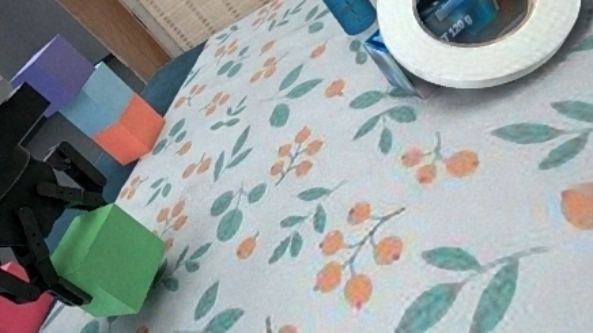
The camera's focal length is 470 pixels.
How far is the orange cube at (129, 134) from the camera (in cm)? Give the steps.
True size ≈ 9.7 cm
Edges: (111, 154), (154, 110)
Size in pixels = √((154 - 111)² + (154 - 110)²) = 62 px
Distance = focal length · true size / size in pixels = 470 · 9.7 / 62 = 73.5 cm
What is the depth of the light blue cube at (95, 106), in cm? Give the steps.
True size ≈ 9.6 cm
Edges: (78, 127), (119, 78)
Size in pixels = √((119 - 78)² + (127 - 78)²) = 64 px
Distance = focal length · true size / size in pixels = 470 · 9.6 / 64 = 70.5 cm
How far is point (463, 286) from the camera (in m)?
0.26
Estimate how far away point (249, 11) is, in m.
0.96
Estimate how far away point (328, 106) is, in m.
0.47
